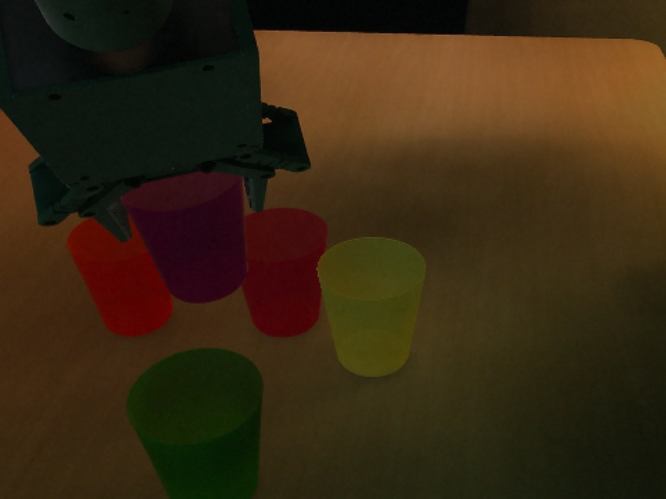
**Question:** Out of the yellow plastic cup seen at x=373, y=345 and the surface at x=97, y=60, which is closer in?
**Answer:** the surface at x=97, y=60

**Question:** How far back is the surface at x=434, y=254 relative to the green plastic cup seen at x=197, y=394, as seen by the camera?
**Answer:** 20.6 cm

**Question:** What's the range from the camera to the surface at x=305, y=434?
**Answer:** 50.6 cm

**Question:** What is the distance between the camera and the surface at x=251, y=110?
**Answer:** 31.3 cm

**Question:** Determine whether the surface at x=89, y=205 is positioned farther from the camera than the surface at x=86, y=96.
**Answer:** yep

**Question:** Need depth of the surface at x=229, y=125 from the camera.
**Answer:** 32.2 cm

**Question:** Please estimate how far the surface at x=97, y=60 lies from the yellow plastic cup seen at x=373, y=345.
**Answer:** 31.9 cm

